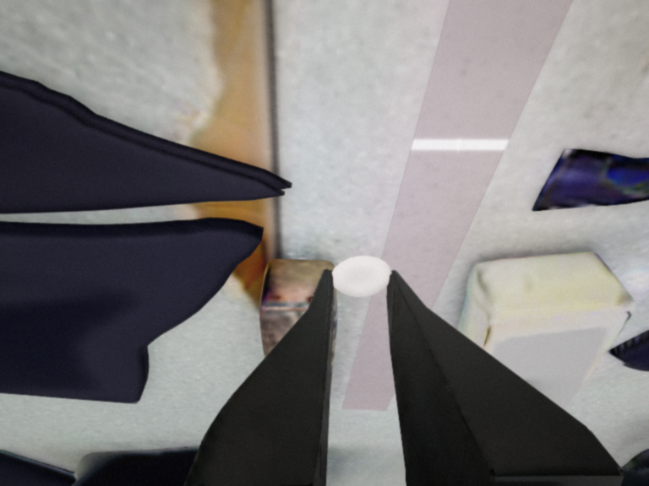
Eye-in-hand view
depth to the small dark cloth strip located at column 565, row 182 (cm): 21.2
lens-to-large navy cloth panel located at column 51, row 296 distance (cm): 25.8
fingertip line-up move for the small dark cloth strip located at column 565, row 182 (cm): 12.5 right; 2.7 up
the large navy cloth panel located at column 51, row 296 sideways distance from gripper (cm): 20.3 left
